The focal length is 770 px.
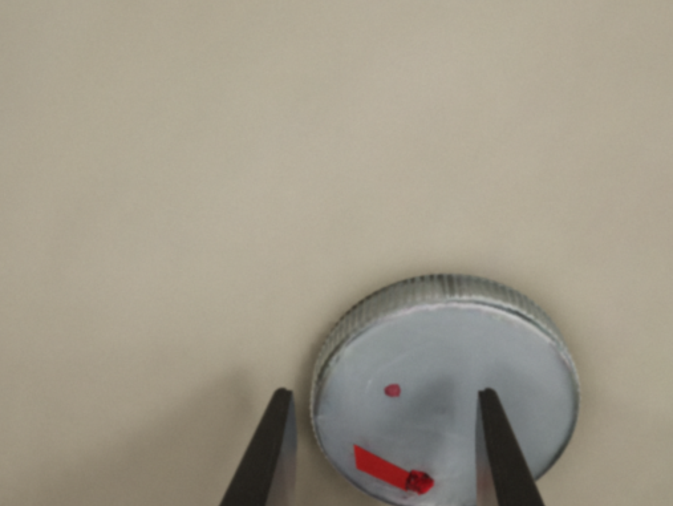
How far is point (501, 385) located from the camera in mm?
142

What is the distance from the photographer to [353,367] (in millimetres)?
142

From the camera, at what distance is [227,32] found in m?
0.125

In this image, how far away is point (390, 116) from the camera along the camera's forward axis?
13.0cm

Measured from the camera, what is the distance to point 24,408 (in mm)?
162

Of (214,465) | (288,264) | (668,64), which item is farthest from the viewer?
(214,465)

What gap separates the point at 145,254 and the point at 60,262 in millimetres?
16

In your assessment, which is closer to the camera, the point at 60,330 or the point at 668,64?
the point at 668,64

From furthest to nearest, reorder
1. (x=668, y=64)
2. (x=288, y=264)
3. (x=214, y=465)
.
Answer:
(x=214, y=465)
(x=288, y=264)
(x=668, y=64)

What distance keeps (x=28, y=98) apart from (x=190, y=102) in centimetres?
2.7

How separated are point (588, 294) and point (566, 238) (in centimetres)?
1.3

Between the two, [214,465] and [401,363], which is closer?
[401,363]

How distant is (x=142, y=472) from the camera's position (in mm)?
169

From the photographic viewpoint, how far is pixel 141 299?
14.9cm

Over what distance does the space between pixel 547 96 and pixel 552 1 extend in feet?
0.050

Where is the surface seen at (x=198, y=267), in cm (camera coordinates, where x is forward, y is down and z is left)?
(14.5, 0.3, 2.5)

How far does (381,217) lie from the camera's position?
138mm

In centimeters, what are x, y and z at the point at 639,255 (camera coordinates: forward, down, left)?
(13.9, 0.1, -5.7)

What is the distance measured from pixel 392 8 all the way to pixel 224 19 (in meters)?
0.027

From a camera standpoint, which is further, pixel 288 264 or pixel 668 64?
pixel 288 264

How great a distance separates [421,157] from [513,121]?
17 millimetres

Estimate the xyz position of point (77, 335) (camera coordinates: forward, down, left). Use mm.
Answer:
(154, 16, 50)

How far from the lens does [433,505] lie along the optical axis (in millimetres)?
157
